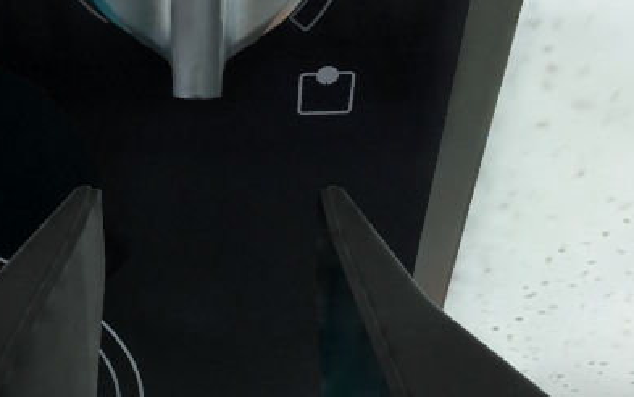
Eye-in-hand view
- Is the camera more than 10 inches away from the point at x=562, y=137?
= no
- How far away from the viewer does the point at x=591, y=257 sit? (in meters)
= 0.224
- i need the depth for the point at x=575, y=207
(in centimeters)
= 21.0
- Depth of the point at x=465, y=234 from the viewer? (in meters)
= 0.213
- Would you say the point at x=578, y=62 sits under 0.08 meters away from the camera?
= no
